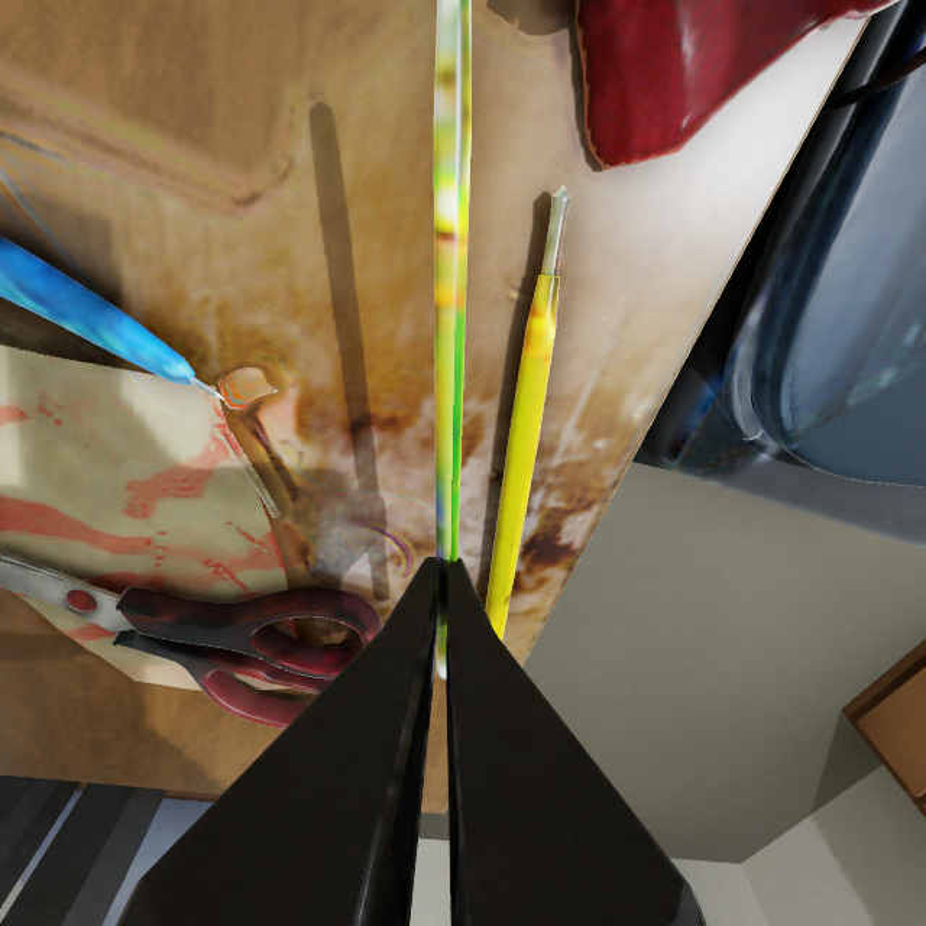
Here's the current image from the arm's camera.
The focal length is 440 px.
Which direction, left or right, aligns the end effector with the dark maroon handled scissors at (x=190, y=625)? left
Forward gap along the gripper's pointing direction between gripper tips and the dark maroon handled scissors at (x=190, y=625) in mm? about 19 mm
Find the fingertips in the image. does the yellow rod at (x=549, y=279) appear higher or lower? higher
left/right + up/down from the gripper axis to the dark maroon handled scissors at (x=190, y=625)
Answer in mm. left: 89 mm / down: 44 mm
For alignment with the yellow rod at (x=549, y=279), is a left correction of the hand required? no
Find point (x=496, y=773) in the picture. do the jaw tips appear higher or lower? higher
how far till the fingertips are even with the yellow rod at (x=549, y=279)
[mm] about 31 mm
